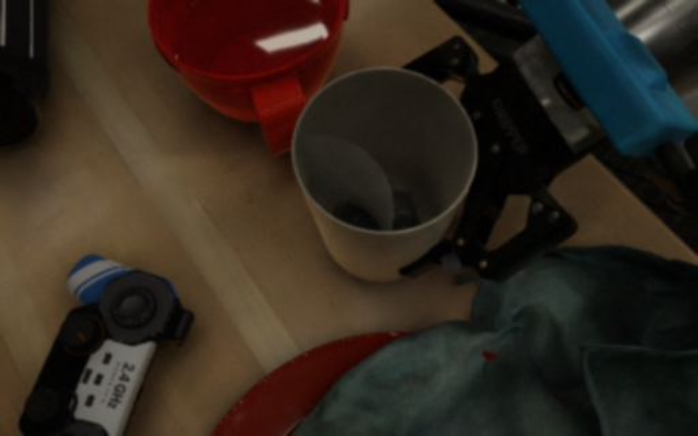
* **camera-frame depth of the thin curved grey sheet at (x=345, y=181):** 14.7 in
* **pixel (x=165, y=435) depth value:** 15.3 in
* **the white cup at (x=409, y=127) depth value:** 15.2 in
